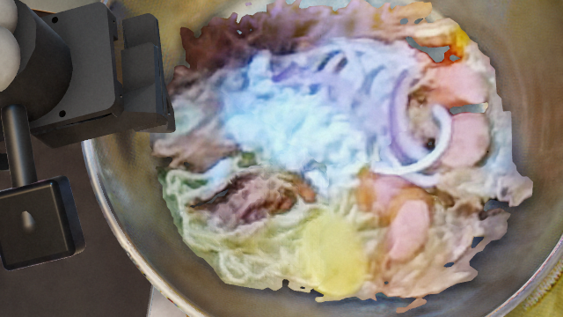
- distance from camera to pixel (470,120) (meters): 1.3
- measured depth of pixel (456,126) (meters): 1.3
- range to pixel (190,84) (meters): 1.3
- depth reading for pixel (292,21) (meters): 1.3
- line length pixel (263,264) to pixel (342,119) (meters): 0.1
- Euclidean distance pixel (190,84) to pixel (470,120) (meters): 0.2
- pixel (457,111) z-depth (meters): 1.3
